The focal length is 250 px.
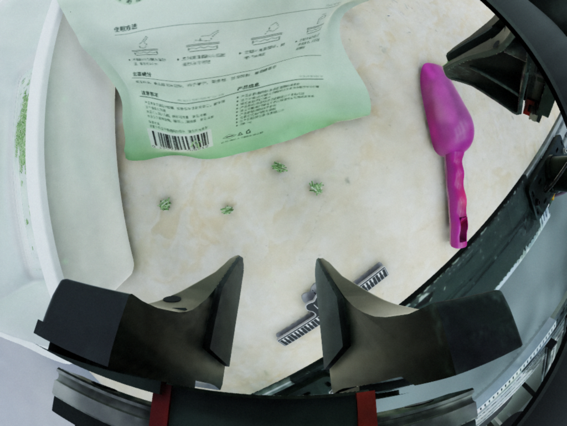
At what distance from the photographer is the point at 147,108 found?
17.7 cm

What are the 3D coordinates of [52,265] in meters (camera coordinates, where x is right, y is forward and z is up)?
(-0.145, 0.103, -0.033)

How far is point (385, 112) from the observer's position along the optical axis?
0.799ft

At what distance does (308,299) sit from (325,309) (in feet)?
0.514

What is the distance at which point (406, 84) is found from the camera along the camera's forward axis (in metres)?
0.240

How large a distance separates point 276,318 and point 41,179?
0.858 ft

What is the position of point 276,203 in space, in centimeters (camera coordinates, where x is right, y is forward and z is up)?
(-0.8, 25.1, 1.0)

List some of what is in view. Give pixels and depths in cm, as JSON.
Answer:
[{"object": "black bag clip", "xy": [294, 331], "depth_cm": 25.6}, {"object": "purple scoop", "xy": [447, 107], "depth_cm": 21.0}]

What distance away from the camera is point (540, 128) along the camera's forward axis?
25.1 centimetres

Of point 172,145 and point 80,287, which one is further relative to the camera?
point 172,145

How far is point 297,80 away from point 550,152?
1.548 ft

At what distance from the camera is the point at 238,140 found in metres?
0.229

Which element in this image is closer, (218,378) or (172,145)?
(218,378)

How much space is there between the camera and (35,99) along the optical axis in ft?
0.292

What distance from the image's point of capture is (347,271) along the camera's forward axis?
26.2cm

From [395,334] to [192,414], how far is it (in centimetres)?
4.3

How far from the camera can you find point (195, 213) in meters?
0.249

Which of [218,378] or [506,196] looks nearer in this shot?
[218,378]
